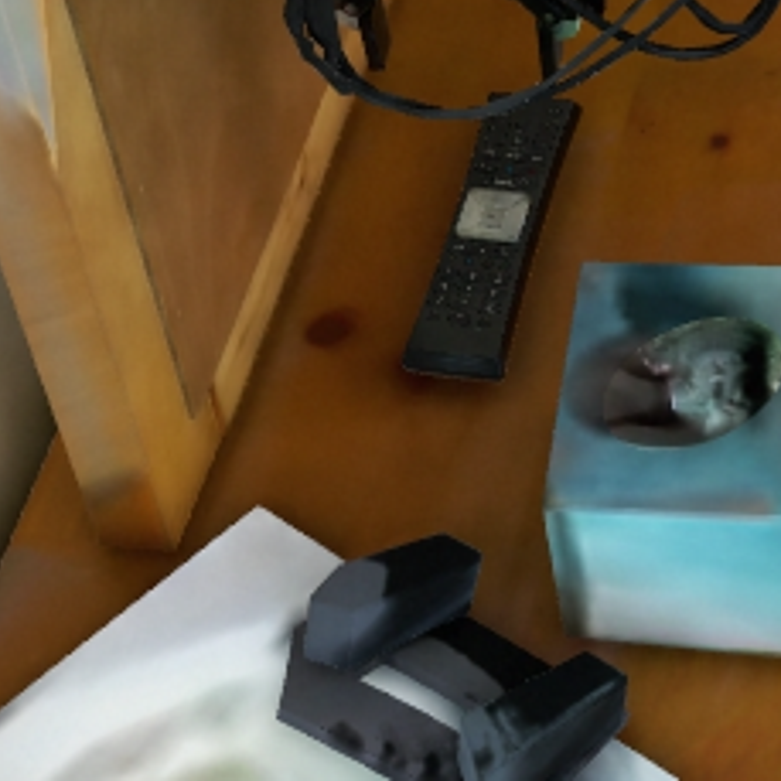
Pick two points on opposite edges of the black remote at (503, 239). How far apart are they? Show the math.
Real size ≈ 4.7 cm
Edges: (450, 224), (538, 249)
Apparent size = √((538 − 450)² + (249 − 224)²) = 91 px
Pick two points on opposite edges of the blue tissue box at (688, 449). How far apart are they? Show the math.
Real size ≈ 17.3 cm
Edges: (675, 647), (702, 266)
Apparent size = √((702 − 675)² + (647 − 266)²) = 382 px
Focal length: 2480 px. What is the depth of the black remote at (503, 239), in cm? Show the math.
Depth = focal length × real size / apparent size = 2480 × 4.7 / 91 = 128.1 cm
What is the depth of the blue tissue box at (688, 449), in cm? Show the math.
Depth = focal length × real size / apparent size = 2480 × 17.3 / 382 = 112.3 cm
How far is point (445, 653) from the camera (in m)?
1.110
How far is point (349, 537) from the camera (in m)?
1.190
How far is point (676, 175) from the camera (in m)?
1.321
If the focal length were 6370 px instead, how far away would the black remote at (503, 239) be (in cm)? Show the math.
Depth = focal length × real size / apparent size = 6370 × 4.7 / 91 = 329.0 cm
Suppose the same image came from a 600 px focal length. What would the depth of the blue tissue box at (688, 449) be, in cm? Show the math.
Depth = focal length × real size / apparent size = 600 × 17.3 / 382 = 27.2 cm
